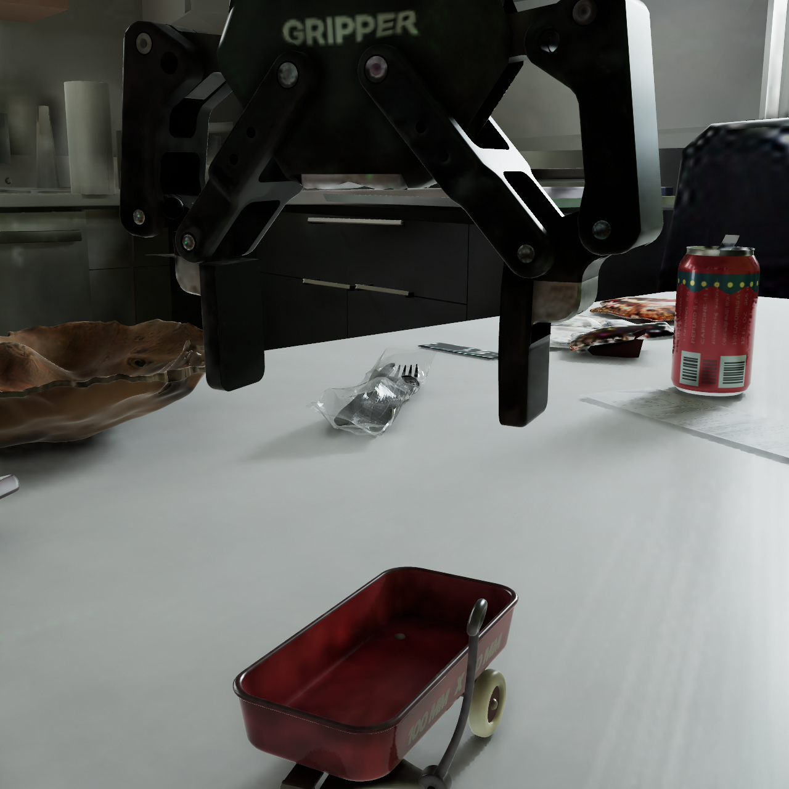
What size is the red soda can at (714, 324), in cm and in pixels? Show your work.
Actual span ≈ 12.9 cm
Edge pixels: (710, 395), (720, 244)
Span in pixels = √((720 − 710)² + (395 − 244)²) = 151 px
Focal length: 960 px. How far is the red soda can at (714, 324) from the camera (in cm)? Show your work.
Depth = focal length × actual span / span in pixels = 960 × 12.9 / 151 = 82.0 cm
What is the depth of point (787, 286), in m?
1.911
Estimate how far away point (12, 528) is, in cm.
49.5
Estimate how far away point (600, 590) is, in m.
0.422
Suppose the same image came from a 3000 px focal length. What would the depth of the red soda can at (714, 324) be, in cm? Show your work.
Depth = focal length × actual span / span in pixels = 3000 × 12.9 / 151 = 256.3 cm
